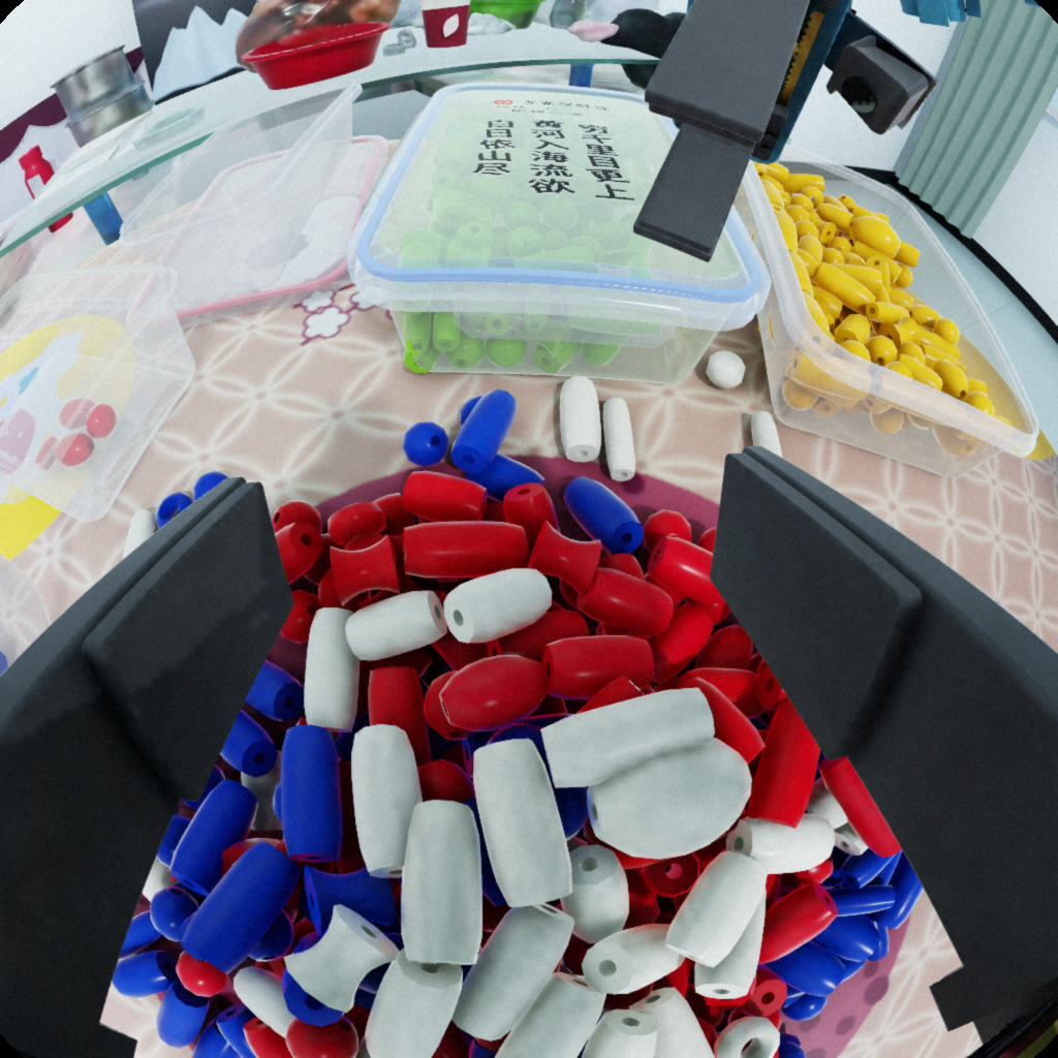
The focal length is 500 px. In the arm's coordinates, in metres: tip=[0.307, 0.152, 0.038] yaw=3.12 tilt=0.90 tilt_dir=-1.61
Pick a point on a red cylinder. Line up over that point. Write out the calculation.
Red cylinder: pixel (521, 684)
Going straight down, the gripper lands at: (498, 605)
Offset right in the picture ≈ 0.003 m
Offset up in the picture ≈ -0.017 m
Picture right, in the arm's axes = (cos(yaw), sin(yaw)) = (cos(3.12), sin(3.12)) = (-1.000, 0.022)
Picture up, in the arm's axes = (-sin(yaw), cos(yaw)) = (-0.022, -1.000)
Move = offset right × picture right + offset up × picture up = 0.003 × (-1.000, 0.022) + (-0.017) × (-0.022, -1.000) = (-0.003, 0.017) m
Target = tip + move = (0.307, 0.152) + (-0.003, 0.017) = (0.304, 0.169) m
Length of the move = √((-0.003)² + 0.017²) = 0.017 m
Lined up before moving (within 0.02 m)? 0.017 < 0.02, so yes
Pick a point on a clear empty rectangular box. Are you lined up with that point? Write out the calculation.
Clear empty rectangular box: pixel (252, 211)
Going straight down, the gripper lands at: (498, 605)
Offset right in the picture ≈ -0.097 m
Offset up in the picture ≈ 0.161 m
Picture right, in the arm's axes = (cos(yaw), sin(yaw)) = (cos(3.12), sin(3.12)) = (-1.000, 0.022)
Picture up, in the arm's axes = (-sin(yaw), cos(yaw)) = (-0.022, -1.000)
Move = offset right × picture right + offset up × picture up = -0.097 × (-1.000, 0.022) + 0.161 × (-0.022, -1.000) = (0.093, -0.163) m
Target = tip + move = (0.307, 0.152) + (0.093, -0.163) = (0.400, -0.011) m
Length of the move = √(0.093² + (-0.163)²) = 0.188 m
Lined up (within 0.02 m)? 0.188 ≥ 0.02, so no
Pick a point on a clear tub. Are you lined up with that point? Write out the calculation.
Clear tub: pixel (86, 341)
Going straight down, the gripper lands at: (498, 605)
Offset right in the picture ≈ -0.239 m
Offset up in the picture ≈ 0.171 m
Picture right, in the arm's axes = (cos(yaw), sin(yaw)) = (cos(3.12), sin(3.12)) = (-1.000, 0.022)
Picture up, in the arm's axes = (-sin(yaw), cos(yaw)) = (-0.022, -1.000)
Move = offset right × picture right + offset up × picture up = -0.239 × (-1.000, 0.022) + 0.171 × (-0.022, -1.000) = (0.235, -0.176) m
Target = tip + move = (0.307, 0.152) + (0.235, -0.176) = (0.542, -0.024) m
Length of the move = √(0.235² + (-0.176)²) = 0.294 m
Lined up (within 0.02 m)? 0.294 ≥ 0.02, so no
